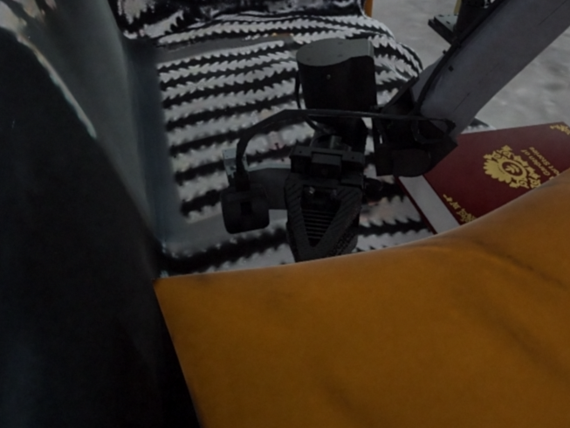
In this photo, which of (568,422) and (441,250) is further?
(441,250)

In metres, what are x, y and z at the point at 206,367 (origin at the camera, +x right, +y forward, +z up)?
(-0.047, 0.295, -0.093)

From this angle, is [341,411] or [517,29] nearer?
[341,411]

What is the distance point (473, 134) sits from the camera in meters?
0.656

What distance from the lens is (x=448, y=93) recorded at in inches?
17.46

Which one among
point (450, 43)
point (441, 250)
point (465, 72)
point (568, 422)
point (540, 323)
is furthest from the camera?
point (450, 43)

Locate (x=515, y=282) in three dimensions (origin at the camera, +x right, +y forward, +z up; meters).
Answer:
(0.143, 0.288, -0.042)

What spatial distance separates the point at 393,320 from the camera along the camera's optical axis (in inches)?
10.87

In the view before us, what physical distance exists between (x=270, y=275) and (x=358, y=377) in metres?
0.115

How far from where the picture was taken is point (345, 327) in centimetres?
27.8

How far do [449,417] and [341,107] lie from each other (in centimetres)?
31.0

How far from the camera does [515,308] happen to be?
10.71 inches

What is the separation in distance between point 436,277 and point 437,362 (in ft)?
0.218

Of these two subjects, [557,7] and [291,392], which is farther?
[557,7]

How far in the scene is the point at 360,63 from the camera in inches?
17.44

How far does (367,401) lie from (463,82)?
316mm

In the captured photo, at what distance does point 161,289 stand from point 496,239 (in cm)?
24.4

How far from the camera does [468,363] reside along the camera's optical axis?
0.813 ft

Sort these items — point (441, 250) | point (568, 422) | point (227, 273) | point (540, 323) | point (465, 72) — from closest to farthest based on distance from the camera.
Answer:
point (568, 422)
point (540, 323)
point (441, 250)
point (227, 273)
point (465, 72)

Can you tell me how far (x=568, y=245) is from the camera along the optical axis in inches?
12.22

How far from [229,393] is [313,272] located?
0.101 metres

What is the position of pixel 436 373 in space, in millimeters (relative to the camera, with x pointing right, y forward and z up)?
(80, 245, -85)

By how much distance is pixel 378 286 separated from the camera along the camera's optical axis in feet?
0.995
